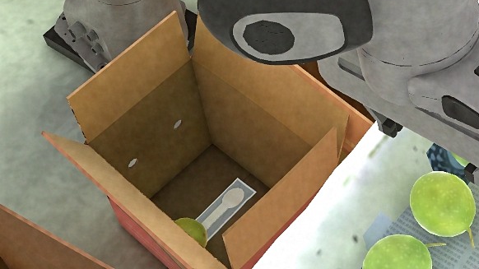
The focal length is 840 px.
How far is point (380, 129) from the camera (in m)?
0.72
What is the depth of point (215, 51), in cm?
104.0
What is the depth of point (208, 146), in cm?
121.7
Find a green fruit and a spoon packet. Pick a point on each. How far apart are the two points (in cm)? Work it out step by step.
Green fruit: pixel (444, 192), depth ~ 70.5 cm
Spoon packet: pixel (228, 200), depth ~ 115.1 cm
Offset in the image plane ~ 24.0 cm
Depth offset = 115.1 - 70.5 = 44.6 cm
Total distance = sqrt(offset in the image plane**2 + depth offset**2) = sqrt(24.0**2 + 44.6**2) = 50.6 cm
